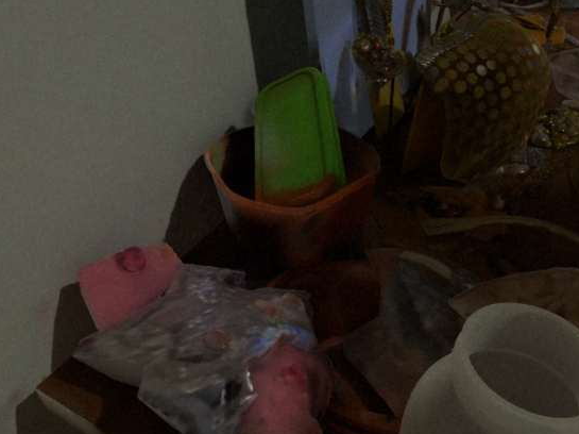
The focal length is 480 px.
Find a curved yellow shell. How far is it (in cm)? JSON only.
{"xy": [505, 89], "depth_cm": 43.2}
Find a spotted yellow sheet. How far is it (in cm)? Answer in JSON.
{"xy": [377, 1], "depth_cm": 51.5}
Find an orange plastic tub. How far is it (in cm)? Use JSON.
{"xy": [326, 237], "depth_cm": 35.7}
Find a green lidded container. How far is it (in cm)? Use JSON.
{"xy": [310, 156], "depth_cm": 35.7}
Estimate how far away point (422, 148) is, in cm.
49.2
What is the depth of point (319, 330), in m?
0.327
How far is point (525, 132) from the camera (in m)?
0.471
